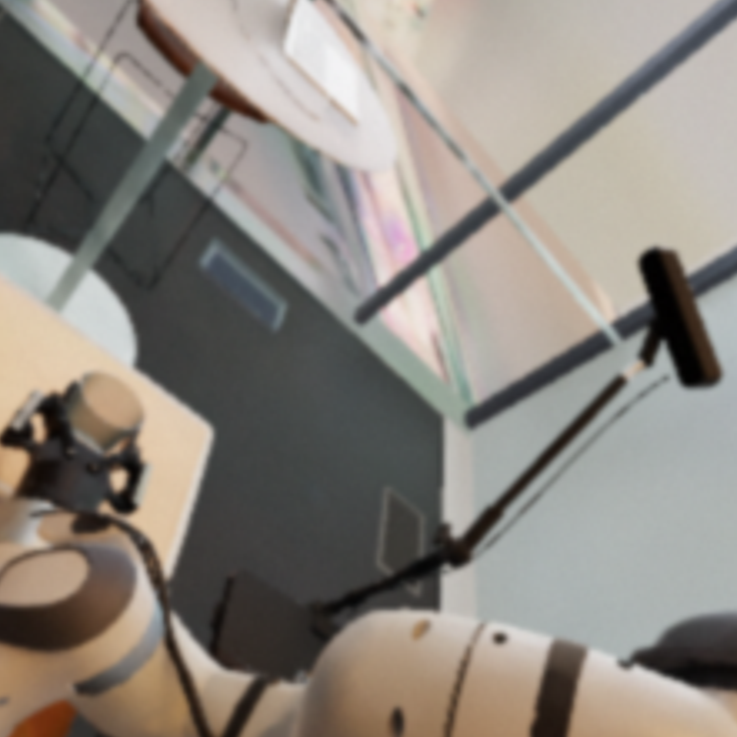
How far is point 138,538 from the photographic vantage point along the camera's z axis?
40.8 cm

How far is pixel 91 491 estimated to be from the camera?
0.51 meters

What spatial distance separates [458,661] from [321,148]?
3.641 ft

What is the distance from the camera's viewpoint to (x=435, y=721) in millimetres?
248

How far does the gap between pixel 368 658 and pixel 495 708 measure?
60 mm

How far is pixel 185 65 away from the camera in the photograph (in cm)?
183.6

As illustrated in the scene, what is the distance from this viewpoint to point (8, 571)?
369mm

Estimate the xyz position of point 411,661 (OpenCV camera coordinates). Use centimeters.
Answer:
(1.7, 13.5, 27.0)

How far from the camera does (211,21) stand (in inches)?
46.90

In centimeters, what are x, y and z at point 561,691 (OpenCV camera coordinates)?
(7.5, 13.4, 25.0)

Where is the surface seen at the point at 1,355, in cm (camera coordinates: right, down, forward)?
(-40.7, -1.1, 63.7)

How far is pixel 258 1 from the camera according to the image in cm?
147.3

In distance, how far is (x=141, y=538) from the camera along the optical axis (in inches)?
16.19

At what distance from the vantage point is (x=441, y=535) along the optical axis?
747 mm
